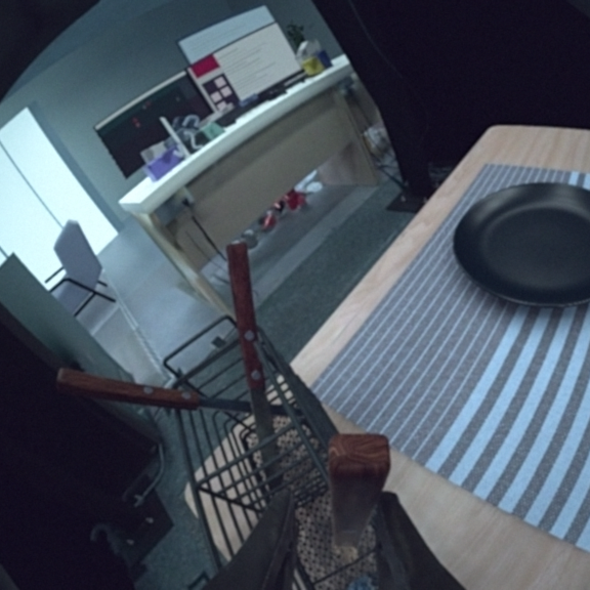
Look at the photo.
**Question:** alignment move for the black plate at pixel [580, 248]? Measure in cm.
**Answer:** 25.9 to the right and 3.0 up

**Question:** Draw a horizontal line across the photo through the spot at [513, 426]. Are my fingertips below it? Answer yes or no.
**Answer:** yes

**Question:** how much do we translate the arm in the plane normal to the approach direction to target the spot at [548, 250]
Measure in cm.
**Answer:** 22.8 to the right and 2.2 up

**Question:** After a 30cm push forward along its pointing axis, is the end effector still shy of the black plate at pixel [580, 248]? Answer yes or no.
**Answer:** no

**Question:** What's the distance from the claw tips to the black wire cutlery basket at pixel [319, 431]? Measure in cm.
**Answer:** 8.0

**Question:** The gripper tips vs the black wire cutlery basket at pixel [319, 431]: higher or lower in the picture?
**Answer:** lower

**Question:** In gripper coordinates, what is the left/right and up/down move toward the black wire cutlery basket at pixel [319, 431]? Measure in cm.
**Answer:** 0.9 to the left and 3.4 down

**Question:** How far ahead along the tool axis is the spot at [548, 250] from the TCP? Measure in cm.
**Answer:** 26.2

